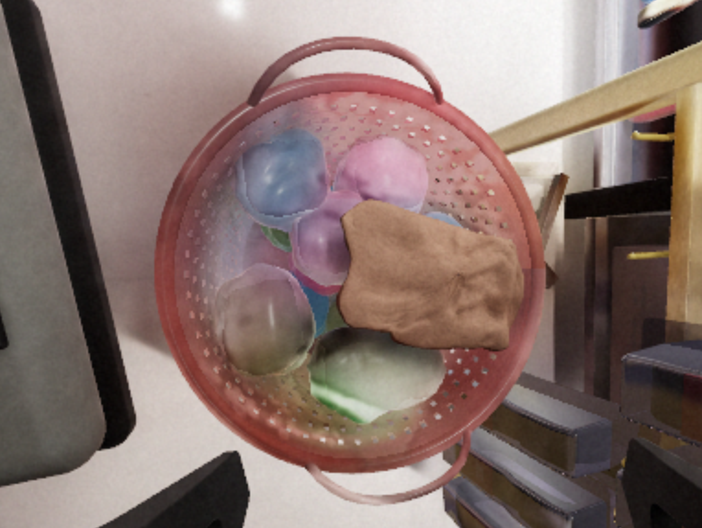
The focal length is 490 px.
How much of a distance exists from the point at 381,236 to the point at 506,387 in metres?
0.192

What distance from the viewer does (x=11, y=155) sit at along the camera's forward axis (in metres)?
0.512

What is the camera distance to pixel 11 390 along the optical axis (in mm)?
496

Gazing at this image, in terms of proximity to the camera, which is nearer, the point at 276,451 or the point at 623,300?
the point at 276,451

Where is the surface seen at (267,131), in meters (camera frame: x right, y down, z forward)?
(-0.059, -0.105, 0.462)

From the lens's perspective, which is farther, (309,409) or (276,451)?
(309,409)

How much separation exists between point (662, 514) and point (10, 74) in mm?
602

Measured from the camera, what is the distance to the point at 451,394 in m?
0.498

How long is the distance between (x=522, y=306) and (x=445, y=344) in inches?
4.04

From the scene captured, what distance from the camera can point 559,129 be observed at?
446 mm

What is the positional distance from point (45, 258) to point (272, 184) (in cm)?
22.7

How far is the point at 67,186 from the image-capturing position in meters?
0.593

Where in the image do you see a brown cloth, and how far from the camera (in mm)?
[408, 269], 404 mm

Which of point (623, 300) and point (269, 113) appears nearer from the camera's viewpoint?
point (269, 113)

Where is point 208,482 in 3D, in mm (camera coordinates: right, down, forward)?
(-26, 44, 97)

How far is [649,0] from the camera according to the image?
64.9 cm

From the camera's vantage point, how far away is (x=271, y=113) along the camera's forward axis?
0.428 m

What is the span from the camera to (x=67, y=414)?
0.512 metres
